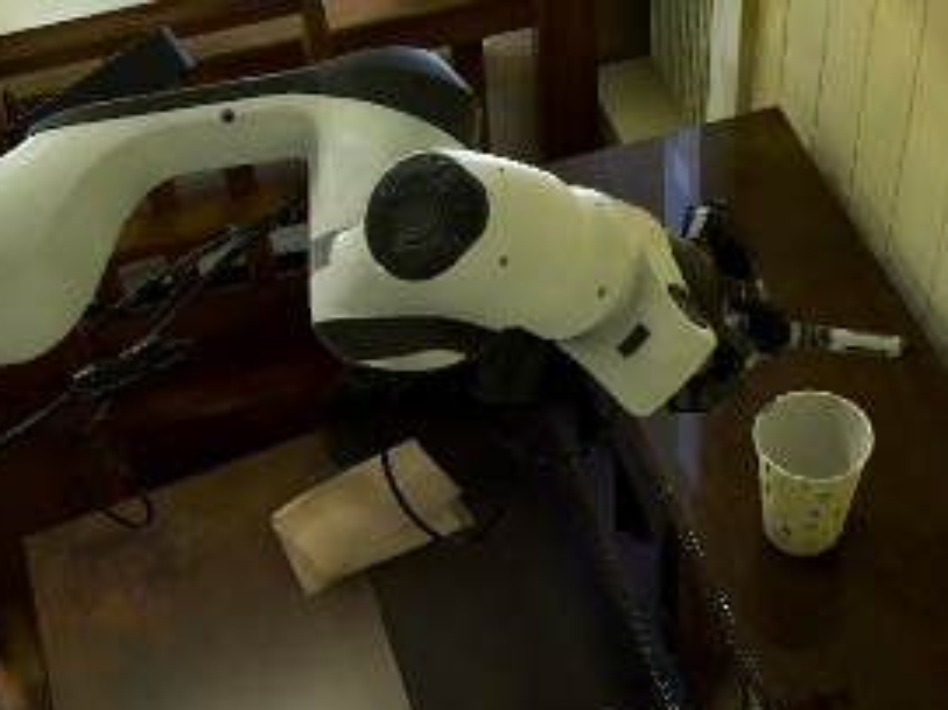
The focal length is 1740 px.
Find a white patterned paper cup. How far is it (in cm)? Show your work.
Pixel: (823, 466)
Edge pixels: (813, 391), (813, 556)
Apparent span = 556 - 391 = 165 px
Real span ≈ 12.9 cm
Depth = focal length · real span / apparent span = 1740 · 12.9 / 165 = 136.0 cm
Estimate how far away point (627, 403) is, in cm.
99.0
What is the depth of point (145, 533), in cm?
178.8
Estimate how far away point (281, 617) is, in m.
1.69
